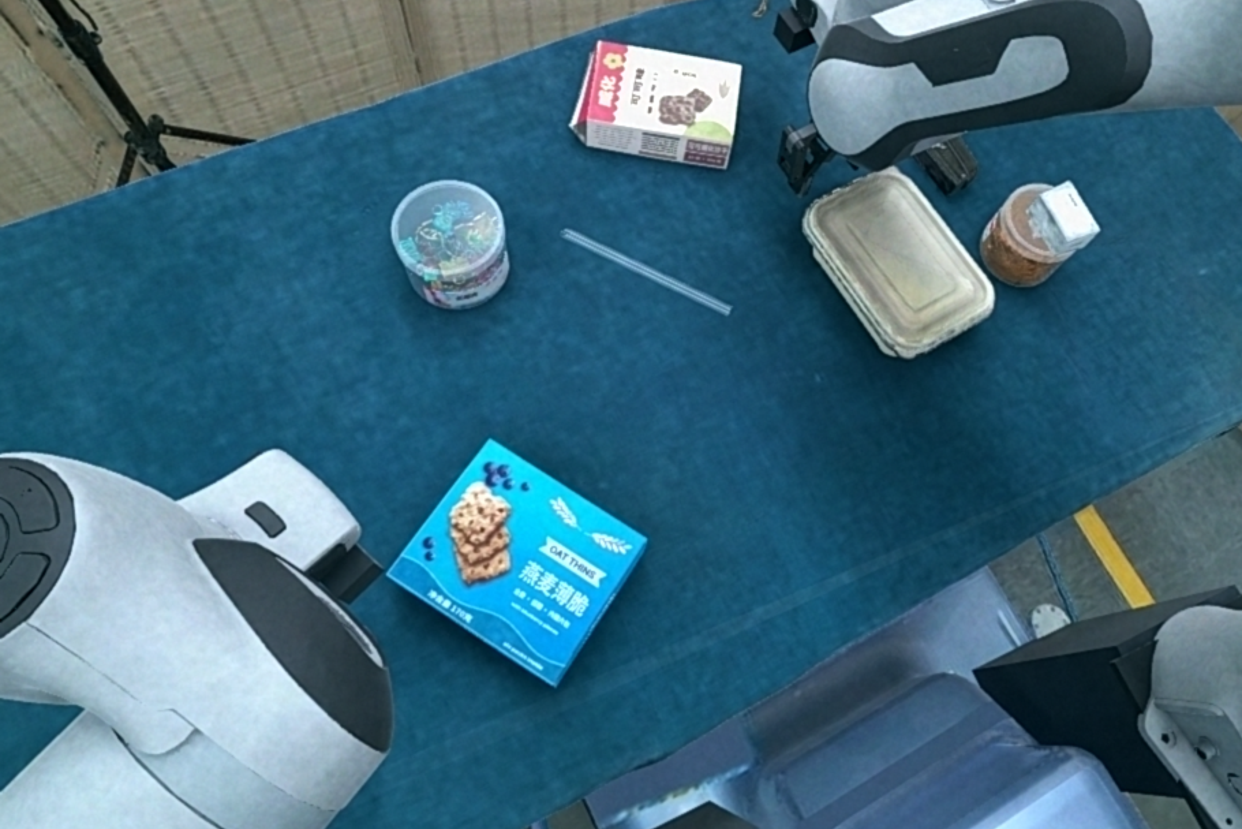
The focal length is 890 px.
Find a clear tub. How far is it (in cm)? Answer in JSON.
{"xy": [487, 287], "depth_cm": 83.2}
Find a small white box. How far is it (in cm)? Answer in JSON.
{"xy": [1063, 211], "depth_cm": 84.7}
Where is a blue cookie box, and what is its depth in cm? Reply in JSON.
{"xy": [554, 559], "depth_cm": 72.6}
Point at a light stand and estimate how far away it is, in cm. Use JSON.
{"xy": [68, 32], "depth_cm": 107.1}
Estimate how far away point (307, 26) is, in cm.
144.7
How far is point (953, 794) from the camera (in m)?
0.799
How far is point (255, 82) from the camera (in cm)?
148.9
